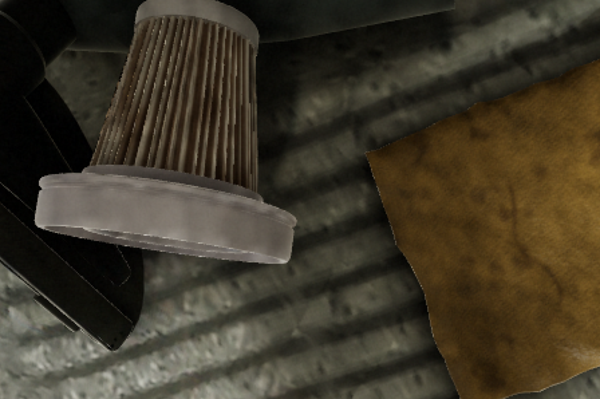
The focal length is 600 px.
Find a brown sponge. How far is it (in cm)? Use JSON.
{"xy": [596, 275], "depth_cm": 26.2}
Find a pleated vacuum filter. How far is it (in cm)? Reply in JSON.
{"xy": [204, 196], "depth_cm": 19.8}
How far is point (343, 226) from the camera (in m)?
0.289
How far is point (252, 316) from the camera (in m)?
0.303
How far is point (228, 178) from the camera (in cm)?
22.2
